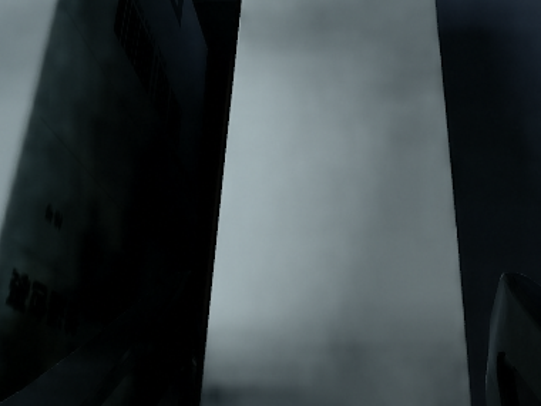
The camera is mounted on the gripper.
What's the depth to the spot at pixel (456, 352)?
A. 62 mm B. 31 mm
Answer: A.
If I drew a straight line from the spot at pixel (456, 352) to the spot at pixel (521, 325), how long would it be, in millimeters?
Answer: 15 mm
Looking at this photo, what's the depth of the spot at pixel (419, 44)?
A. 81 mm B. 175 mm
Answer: A.
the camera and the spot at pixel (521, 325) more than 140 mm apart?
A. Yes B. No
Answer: B.
